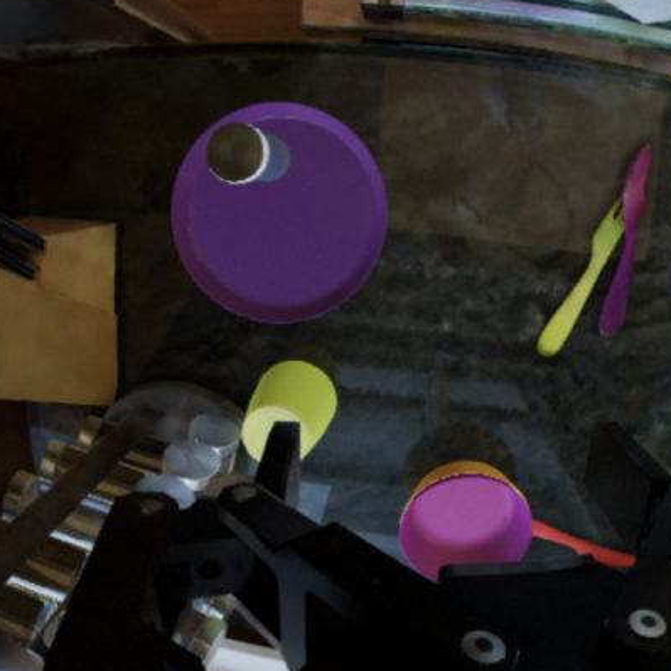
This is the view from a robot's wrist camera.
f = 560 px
the purple utensil at (634, 211) camera depth	0.420 meters.
camera range to the purple plate at (282, 253)	0.479 meters.
pixel (37, 395) to the purple utensil at (634, 211) dist	0.509 meters.
